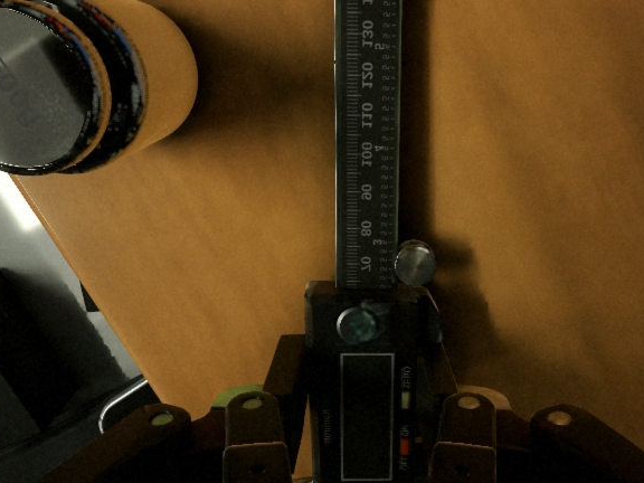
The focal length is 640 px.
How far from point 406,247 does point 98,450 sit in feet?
0.289

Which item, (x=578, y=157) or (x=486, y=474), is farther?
(x=578, y=157)

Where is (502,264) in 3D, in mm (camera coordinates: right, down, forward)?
(53, 7, 186)

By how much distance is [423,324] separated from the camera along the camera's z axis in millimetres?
174

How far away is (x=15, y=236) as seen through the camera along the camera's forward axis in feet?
1.166

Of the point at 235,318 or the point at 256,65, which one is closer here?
the point at 256,65

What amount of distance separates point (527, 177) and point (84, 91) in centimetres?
11.7

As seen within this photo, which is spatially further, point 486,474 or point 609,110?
point 609,110

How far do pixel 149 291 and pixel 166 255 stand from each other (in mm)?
13

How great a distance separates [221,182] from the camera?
18.4 cm

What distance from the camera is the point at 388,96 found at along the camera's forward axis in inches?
6.42

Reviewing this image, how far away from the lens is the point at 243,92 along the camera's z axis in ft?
0.577

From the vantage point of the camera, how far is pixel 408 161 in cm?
17.9

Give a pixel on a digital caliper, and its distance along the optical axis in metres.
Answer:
(351, 385), 0.175 metres

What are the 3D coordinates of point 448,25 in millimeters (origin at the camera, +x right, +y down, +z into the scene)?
(33, -57, 167)

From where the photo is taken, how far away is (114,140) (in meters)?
0.136

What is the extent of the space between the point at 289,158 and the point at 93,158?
0.058 m

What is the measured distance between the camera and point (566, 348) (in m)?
0.193
